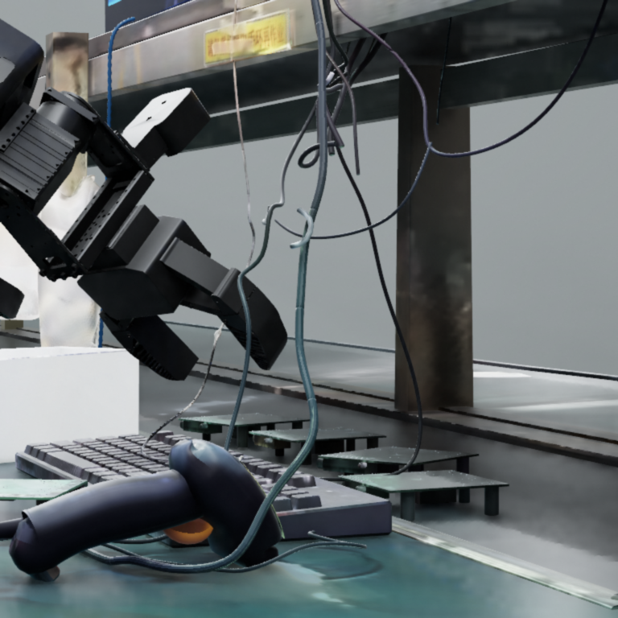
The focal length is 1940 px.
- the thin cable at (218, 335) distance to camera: 1.5 meters
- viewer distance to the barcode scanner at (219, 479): 1.1 meters
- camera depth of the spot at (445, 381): 2.1 meters
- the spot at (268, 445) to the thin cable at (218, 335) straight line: 0.2 meters
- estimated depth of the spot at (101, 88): 1.9 meters
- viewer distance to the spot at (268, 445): 1.7 meters
